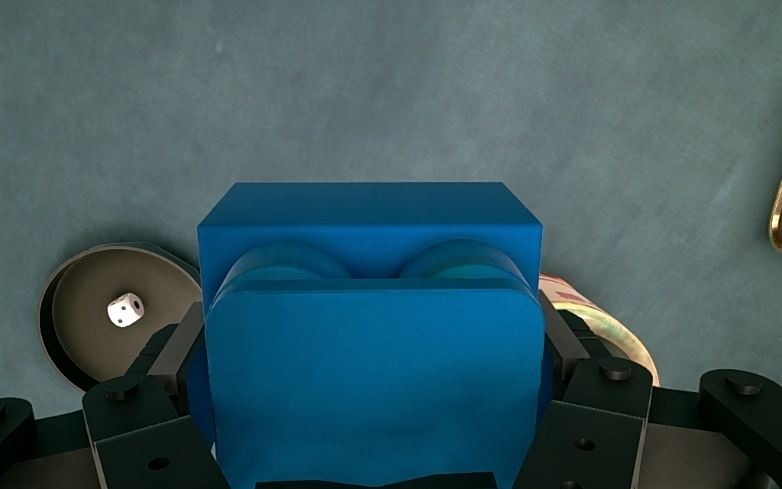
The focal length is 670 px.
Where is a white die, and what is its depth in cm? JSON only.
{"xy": [121, 317], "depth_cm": 30.7}
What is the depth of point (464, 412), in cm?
10.9
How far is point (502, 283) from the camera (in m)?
0.106
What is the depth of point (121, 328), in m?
0.321
